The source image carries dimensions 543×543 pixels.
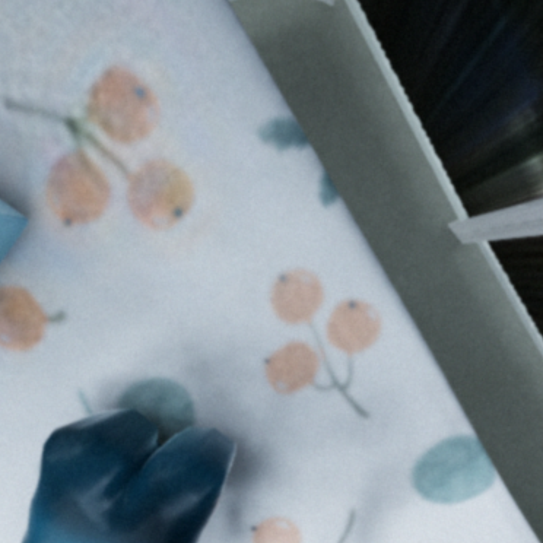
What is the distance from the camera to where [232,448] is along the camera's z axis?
13.7cm

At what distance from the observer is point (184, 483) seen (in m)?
0.116

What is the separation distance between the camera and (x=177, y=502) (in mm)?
115

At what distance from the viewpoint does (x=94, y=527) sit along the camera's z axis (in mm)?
118

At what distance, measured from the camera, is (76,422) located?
0.441 ft

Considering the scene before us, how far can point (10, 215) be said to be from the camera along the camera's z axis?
14.9cm

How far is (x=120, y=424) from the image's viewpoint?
0.135 metres
